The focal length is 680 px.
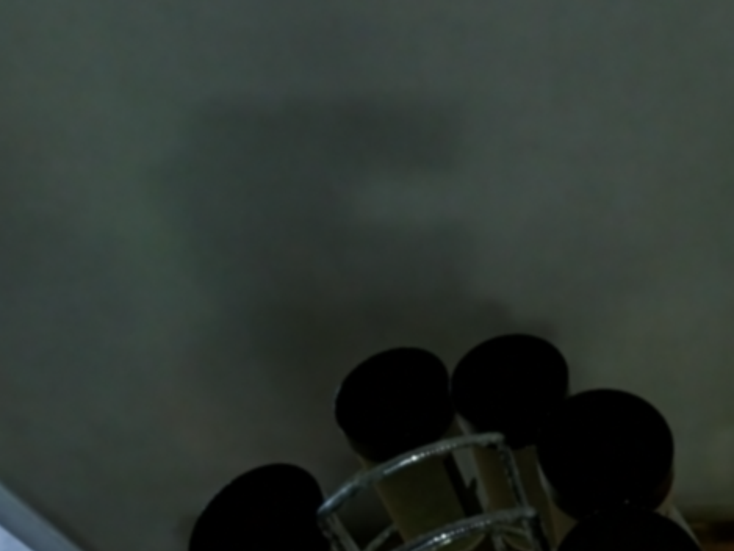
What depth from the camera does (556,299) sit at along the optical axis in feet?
1.067

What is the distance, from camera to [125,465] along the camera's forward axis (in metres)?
0.507

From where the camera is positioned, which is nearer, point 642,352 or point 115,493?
point 642,352

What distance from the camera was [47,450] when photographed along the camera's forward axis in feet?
1.668

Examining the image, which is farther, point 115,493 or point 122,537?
point 122,537

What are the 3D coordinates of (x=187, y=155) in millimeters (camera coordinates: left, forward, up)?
(73, 311, 53)

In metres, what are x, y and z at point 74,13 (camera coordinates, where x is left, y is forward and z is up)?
(0.105, 0.275, 0.099)

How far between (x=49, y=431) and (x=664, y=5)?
1.475ft

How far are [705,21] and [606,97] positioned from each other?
0.045 meters

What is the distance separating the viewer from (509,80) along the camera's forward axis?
9.91 inches

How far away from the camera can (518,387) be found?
0.790ft

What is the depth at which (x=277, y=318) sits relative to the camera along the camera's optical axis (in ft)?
1.227

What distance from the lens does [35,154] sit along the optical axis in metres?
0.328

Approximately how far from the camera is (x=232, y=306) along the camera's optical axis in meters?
0.374

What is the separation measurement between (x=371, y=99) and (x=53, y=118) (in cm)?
13.6

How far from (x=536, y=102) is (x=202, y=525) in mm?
191

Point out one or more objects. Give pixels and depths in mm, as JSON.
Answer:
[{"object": "seasoning rack", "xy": [349, 490], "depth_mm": 204}]
